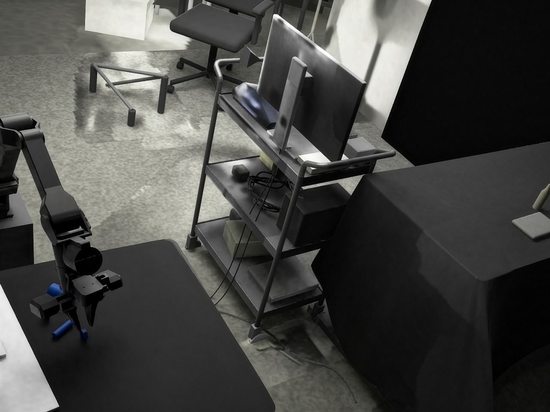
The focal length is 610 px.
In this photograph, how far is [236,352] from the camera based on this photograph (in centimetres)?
140.5

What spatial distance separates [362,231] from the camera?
2.278 m

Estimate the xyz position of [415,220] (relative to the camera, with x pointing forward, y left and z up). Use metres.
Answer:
(2.081, -0.481, -0.049)

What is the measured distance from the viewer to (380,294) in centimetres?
226.0

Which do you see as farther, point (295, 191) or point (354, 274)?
point (354, 274)

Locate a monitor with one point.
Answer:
[294,79]

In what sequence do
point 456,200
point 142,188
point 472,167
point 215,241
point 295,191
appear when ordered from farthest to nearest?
point 142,188
point 215,241
point 472,167
point 456,200
point 295,191

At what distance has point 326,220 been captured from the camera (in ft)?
7.585

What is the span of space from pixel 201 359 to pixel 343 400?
1.210m

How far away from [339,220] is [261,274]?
1.490ft

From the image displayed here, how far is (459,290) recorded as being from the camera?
1952 millimetres

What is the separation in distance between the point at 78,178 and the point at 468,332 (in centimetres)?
211.1

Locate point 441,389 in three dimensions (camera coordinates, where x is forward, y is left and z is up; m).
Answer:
(2.071, -0.566, -0.626)

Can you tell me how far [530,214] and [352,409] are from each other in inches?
39.92

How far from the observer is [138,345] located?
4.461ft

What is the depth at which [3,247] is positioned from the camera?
1.595m

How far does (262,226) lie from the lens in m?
2.384

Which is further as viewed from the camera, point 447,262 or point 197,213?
point 197,213
